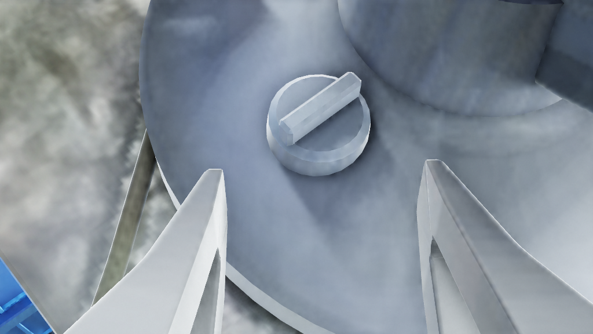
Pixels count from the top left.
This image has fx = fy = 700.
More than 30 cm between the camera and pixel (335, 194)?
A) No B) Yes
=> A) No
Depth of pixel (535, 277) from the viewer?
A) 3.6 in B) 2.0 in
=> A) 3.6 in
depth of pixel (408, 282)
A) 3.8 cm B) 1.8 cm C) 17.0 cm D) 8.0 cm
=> C) 17.0 cm
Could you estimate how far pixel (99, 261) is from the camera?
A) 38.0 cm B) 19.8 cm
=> B) 19.8 cm
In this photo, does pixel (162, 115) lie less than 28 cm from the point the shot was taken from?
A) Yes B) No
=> A) Yes
